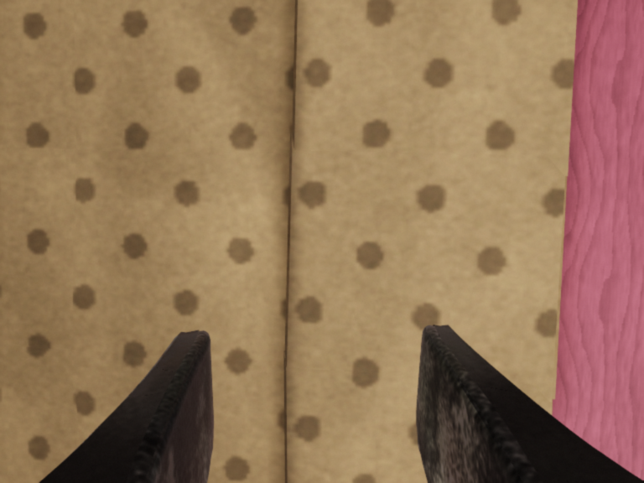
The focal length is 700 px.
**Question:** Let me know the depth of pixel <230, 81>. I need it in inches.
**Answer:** 8.7 inches

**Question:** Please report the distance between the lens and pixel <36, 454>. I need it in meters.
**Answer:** 0.242 meters

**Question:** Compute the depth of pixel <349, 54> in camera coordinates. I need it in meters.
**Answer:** 0.209 meters

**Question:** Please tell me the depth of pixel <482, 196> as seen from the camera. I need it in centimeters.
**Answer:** 20.6 centimeters

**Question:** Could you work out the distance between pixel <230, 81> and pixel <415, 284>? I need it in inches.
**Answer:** 3.4 inches

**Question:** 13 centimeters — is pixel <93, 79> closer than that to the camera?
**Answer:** No

